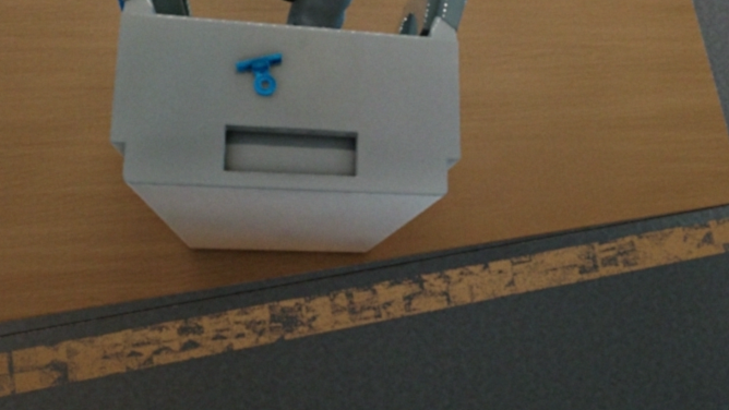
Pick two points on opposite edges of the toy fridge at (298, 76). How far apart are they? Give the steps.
Actual size ≈ 37.8 cm
Endpoints: (116, 67), (458, 85)
Apparent size = √((458 - 116)² + (85 - 67)²) = 342 px
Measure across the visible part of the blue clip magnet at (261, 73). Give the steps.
Actual size ≈ 4.2 cm
Endpoints: (258, 58), (266, 95)
Apparent size = √((266 - 258)² + (95 - 58)²) = 38 px
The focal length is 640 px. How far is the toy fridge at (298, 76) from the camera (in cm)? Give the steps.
Distance = focal length · actual size / apparent size = 640 · 37.8 / 342 = 70.7 cm
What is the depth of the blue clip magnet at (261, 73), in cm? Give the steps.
Distance = focal length · actual size / apparent size = 640 · 4.2 / 38 = 70.7 cm
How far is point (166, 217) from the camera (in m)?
0.871
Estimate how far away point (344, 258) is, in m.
1.269
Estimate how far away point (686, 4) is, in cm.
152.1
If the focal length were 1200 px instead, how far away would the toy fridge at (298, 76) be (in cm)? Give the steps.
Distance = focal length · actual size / apparent size = 1200 · 37.8 / 342 = 132.6 cm
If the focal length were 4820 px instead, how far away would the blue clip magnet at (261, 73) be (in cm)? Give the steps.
Distance = focal length · actual size / apparent size = 4820 · 4.2 / 38 = 532.7 cm
